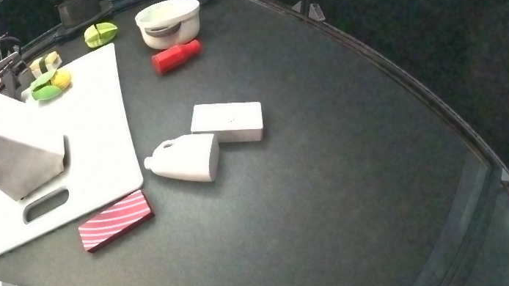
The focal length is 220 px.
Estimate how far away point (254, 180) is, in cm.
20.1
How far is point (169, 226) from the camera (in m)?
0.17
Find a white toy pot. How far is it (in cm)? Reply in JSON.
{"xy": [179, 26], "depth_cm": 31.1}
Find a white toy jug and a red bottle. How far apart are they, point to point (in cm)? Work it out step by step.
White toy jug: at (203, 152), depth: about 18.5 cm
Red bottle: at (183, 51), depth: about 29.8 cm
Offset in the image plane: about 14.6 cm
Depth offset = 29.8 - 18.5 = 11.3 cm
Distance = sqrt(offset in the image plane^2 + depth offset^2) = sqrt(14.6^2 + 11.3^2) = 18.5 cm
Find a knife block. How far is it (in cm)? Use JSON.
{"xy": [1, 125], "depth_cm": 12.3}
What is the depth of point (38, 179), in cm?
17.0
